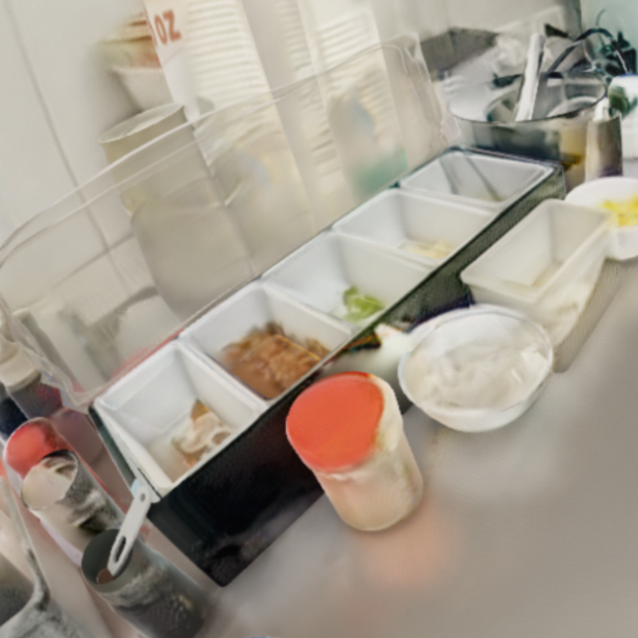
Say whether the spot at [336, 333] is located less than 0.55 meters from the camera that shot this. yes
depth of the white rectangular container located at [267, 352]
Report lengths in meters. 0.48
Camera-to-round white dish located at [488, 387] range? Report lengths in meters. 0.34
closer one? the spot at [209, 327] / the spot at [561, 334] spot at [561, 334]
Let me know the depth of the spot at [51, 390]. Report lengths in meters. 0.46
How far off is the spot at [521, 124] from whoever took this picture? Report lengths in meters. 0.52
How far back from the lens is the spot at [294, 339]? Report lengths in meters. 0.48
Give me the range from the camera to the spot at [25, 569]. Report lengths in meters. 0.34
